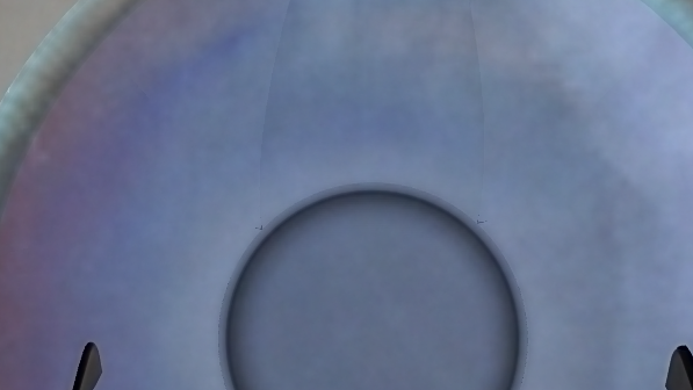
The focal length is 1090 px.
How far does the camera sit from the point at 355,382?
206 millimetres

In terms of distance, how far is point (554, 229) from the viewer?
0.168 m

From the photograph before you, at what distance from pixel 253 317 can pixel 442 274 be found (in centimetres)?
3.7

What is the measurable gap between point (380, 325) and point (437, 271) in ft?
0.049

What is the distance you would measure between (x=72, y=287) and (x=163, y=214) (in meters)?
0.027

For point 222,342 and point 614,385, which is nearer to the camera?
point 614,385

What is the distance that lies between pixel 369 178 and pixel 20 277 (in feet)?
0.340

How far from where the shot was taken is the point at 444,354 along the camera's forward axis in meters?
0.207

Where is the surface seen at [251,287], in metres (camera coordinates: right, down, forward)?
(-0.018, 0.018, 0.209)

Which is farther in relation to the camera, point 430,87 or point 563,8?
point 430,87

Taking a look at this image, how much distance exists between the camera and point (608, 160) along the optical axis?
0.134 metres

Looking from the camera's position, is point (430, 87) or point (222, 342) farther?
point (222, 342)

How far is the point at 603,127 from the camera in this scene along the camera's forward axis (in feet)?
0.426

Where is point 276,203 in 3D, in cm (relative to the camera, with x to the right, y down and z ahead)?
(-1.3, 0.2, 19.8)

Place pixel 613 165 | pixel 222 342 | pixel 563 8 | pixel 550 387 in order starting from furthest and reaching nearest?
1. pixel 222 342
2. pixel 550 387
3. pixel 613 165
4. pixel 563 8

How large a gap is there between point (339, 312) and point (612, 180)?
8.3cm

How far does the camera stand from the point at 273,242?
0.210 meters

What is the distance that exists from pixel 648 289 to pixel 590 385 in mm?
28

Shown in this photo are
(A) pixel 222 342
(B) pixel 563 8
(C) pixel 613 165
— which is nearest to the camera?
(B) pixel 563 8

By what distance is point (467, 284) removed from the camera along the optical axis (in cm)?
20.9

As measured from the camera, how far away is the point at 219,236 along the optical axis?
181 millimetres

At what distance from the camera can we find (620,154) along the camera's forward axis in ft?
0.428

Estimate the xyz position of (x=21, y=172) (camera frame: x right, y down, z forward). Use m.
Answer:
(-0.030, -0.002, 0.101)
